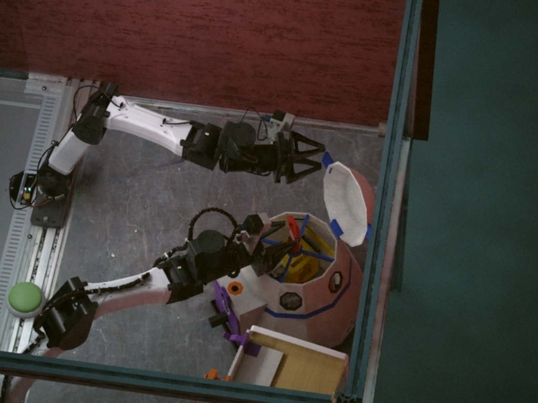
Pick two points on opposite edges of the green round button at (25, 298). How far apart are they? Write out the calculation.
Real size ≈ 8.2 cm
Opposite edges: (16, 317), (33, 283)
Size in pixels = √((33 - 16)² + (317 - 283)²) = 38 px
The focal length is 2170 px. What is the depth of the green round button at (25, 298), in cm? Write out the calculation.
Depth = focal length × real size / size in pixels = 2170 × 8.2 / 38 = 468.3 cm
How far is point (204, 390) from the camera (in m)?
3.581
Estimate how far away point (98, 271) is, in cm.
479.8
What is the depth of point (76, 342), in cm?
435.9
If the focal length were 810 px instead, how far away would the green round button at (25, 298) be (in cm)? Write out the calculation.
Depth = focal length × real size / size in pixels = 810 × 8.2 / 38 = 174.8 cm
